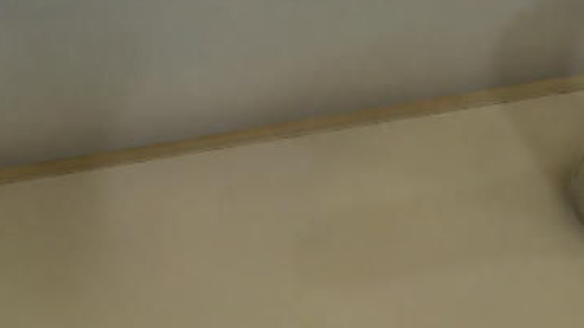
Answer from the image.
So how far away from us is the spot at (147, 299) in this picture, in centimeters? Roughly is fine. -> 37 centimeters
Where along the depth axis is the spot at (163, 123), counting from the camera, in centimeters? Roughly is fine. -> 38 centimeters
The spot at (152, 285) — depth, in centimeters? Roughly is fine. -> 37 centimeters
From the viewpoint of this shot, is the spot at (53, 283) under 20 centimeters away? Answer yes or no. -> No
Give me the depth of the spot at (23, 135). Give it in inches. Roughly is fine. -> 15 inches
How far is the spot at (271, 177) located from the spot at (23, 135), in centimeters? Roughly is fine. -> 8 centimeters
